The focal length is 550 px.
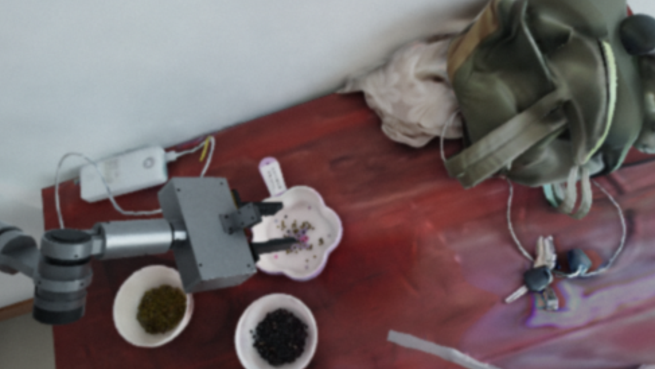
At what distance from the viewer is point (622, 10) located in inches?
28.15

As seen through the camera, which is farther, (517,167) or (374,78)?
(374,78)

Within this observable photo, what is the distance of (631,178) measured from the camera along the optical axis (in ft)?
2.752

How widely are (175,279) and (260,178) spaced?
0.697ft

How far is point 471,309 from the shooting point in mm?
824

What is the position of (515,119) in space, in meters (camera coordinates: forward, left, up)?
(0.758, -0.264, 0.091)

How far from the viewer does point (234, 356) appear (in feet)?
2.840

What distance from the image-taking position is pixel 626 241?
2.666 feet

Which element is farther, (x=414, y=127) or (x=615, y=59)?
(x=414, y=127)

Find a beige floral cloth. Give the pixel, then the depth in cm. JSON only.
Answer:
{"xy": [424, 111], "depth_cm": 86.7}

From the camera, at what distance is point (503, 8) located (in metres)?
0.760

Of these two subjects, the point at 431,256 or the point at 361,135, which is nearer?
the point at 431,256

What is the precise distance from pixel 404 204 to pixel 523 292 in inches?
8.86

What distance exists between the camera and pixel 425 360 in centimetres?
81.4

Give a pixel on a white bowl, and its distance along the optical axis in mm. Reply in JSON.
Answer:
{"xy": [258, 357], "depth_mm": 842}

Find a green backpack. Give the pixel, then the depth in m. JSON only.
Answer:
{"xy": [592, 81], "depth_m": 0.726}

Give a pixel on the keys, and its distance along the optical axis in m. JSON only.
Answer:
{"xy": [549, 259], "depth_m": 0.812}

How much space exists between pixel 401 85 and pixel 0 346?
1.553 meters

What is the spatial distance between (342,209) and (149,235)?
343 millimetres

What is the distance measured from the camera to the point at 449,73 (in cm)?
84.7

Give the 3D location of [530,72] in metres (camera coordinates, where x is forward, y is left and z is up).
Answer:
(0.774, -0.292, 0.161)
